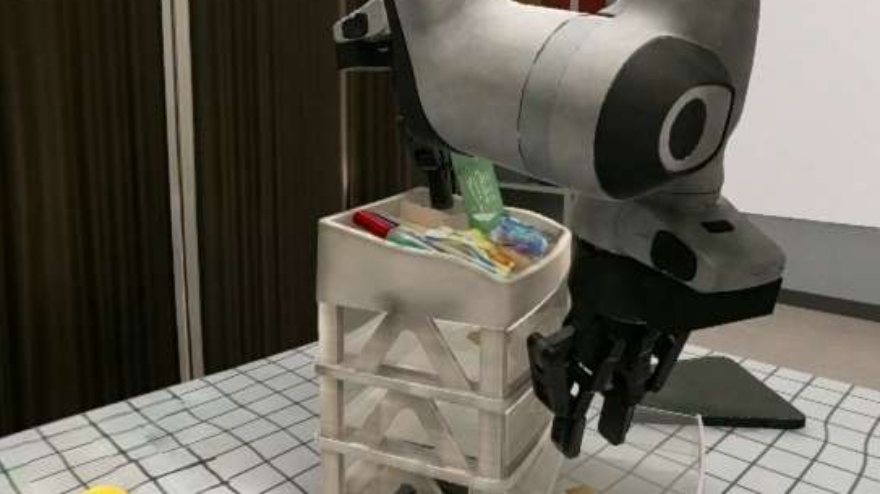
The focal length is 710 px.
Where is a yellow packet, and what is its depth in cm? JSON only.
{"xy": [483, 250], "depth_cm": 54.8}
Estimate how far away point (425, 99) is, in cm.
42.0
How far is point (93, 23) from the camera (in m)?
1.032
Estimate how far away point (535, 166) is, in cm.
38.4
